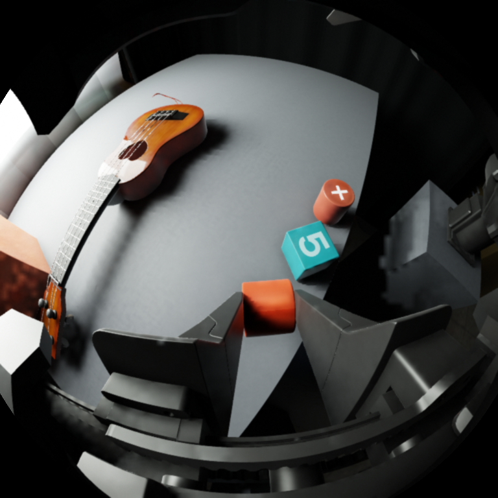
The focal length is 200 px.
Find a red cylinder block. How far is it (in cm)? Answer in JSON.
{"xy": [278, 301], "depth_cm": 10.2}
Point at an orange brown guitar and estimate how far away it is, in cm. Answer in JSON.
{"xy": [158, 150], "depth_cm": 17.4}
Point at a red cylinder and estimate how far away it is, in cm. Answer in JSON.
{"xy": [324, 208], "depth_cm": 15.3}
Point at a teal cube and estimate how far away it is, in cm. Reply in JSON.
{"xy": [299, 255], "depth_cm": 12.7}
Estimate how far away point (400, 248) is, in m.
0.230
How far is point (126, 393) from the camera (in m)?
0.031
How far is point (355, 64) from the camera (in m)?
0.376
